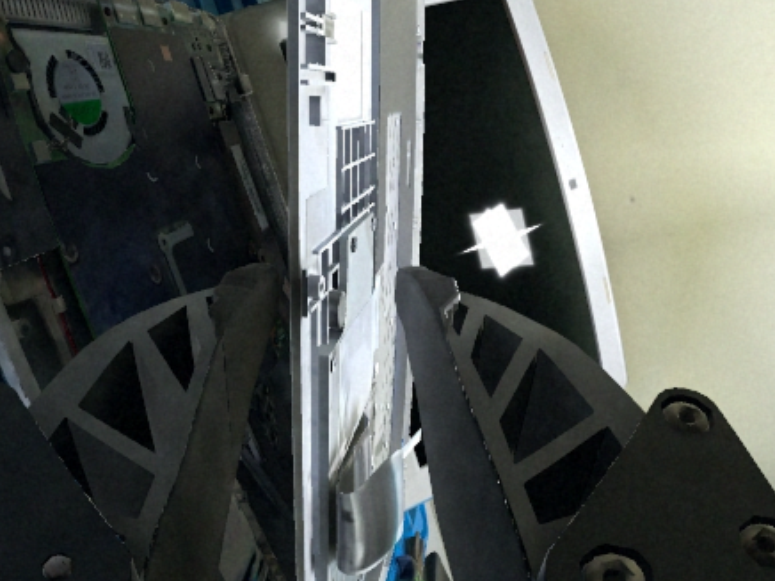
the laptop cover panel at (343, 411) left-right offset relative to the gripper (millimetres) ... 4 to the right
the surface at (733, 267) left-right offset relative to the gripper (millimetres) ... 306 to the right
the surface at (239, 95) left-right offset relative to the gripper (millimetres) ... 43 to the left
the surface at (592, 233) left-right offset relative to the gripper (millimetres) ... 172 to the right
gripper advance needed to reach the laptop cover panel (millimetres) ... 12
